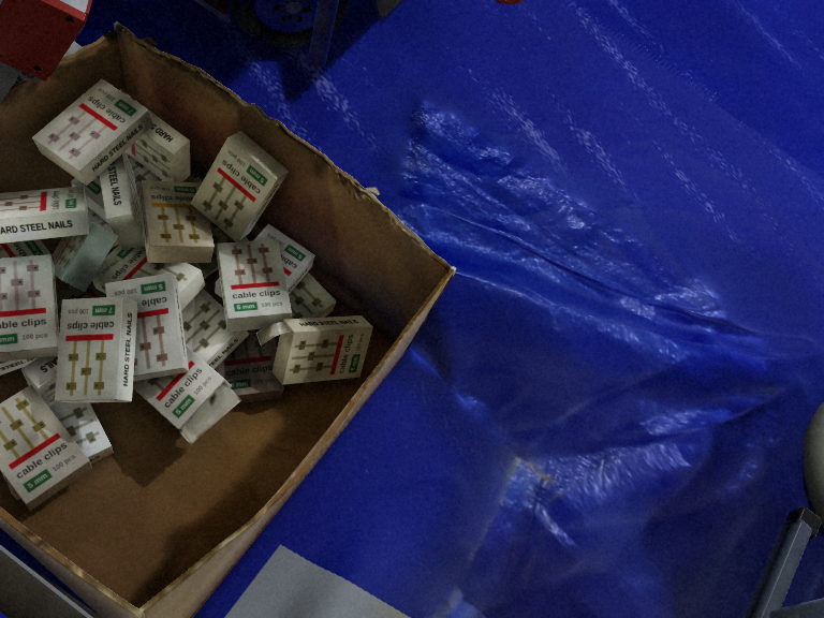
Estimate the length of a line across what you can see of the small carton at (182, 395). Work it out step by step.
Real size: about 6.2 cm
Edge pixels: (163, 415), (211, 366)
Size in pixels = sqrt((211 - 163)^2 + (415 - 366)^2) = 69 px
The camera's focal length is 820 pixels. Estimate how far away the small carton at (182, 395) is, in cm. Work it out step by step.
Distance from the camera = focal length * real size / size in pixels = 820 * 6.2 / 69 = 73.7 cm
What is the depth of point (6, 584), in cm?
72.7
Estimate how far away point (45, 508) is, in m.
0.76
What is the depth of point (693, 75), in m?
1.23
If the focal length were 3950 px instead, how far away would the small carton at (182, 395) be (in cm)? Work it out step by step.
Distance from the camera = focal length * real size / size in pixels = 3950 * 6.2 / 69 = 354.9 cm
